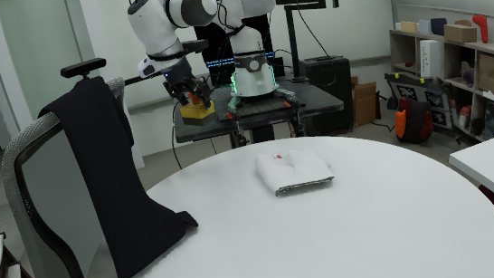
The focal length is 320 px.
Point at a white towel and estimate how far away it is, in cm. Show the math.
Location: (283, 165)
Endpoints: (260, 177), (321, 159)
Span in the image = √((321 - 260)² + (177 - 159)²) = 64 px
True span ≈ 16.3 cm
Depth = focal length × true span / span in the image = 320 × 16.3 / 64 = 81.5 cm
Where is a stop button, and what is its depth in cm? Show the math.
Location: (198, 111)
Endpoints: (180, 108), (216, 112)
Span in the image = √((216 - 180)² + (112 - 108)²) = 36 px
True span ≈ 10.2 cm
Depth = focal length × true span / span in the image = 320 × 10.2 / 36 = 90.7 cm
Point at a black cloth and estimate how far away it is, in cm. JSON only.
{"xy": [107, 171], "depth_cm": 54.0}
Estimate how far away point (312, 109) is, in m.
1.03
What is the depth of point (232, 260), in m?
0.59
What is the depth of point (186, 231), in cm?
69.8
